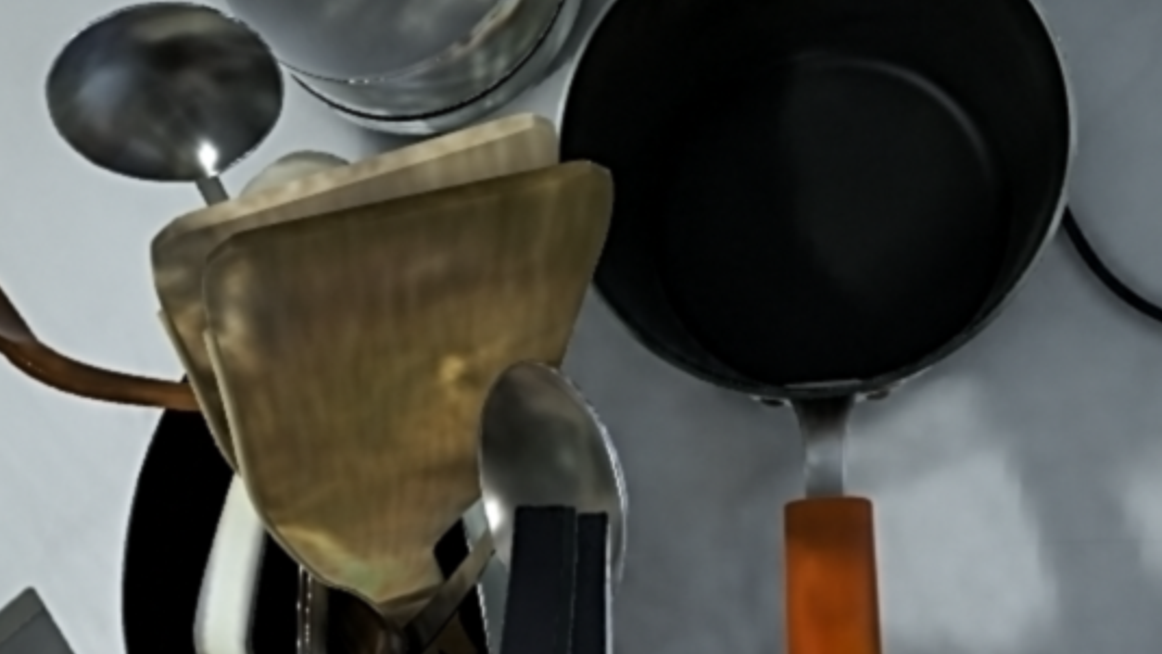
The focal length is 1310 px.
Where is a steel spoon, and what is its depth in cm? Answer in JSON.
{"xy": [216, 98], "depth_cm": 39.3}
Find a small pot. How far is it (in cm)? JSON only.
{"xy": [754, 144], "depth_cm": 55.0}
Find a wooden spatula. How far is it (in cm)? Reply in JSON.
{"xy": [344, 379], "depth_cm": 31.6}
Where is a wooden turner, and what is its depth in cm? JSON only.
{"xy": [268, 207], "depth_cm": 27.6}
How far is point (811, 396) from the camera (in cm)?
42.3
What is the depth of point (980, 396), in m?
0.52
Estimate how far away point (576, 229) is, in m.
0.30
